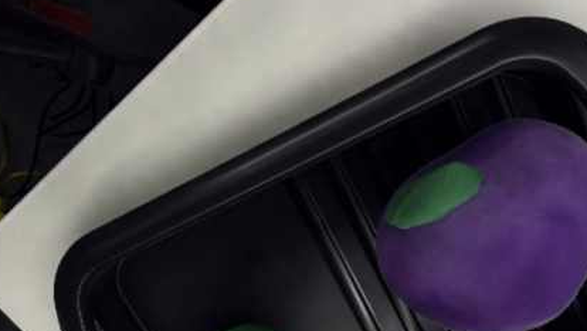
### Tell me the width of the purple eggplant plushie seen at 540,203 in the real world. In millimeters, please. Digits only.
77

